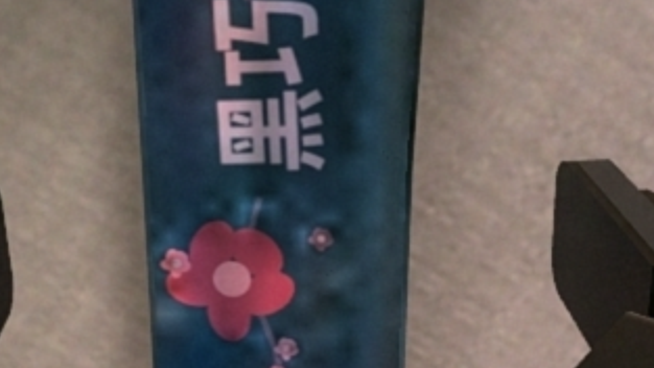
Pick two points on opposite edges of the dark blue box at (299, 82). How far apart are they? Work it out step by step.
Actual size ≈ 5.4 cm
Edge pixels: (136, 87), (419, 80)
Size in the image = √((419 - 136)² + (87 - 80)²) = 283 px
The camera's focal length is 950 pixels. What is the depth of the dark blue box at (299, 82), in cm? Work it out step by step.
Distance from the camera = focal length · actual size / size in the image = 950 · 5.4 / 283 = 18.1 cm
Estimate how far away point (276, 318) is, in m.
0.198
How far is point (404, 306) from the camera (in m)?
0.199
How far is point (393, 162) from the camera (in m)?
0.187
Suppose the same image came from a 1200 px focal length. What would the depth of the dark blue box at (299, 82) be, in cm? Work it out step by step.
Distance from the camera = focal length · actual size / size in the image = 1200 · 5.4 / 283 = 22.9 cm
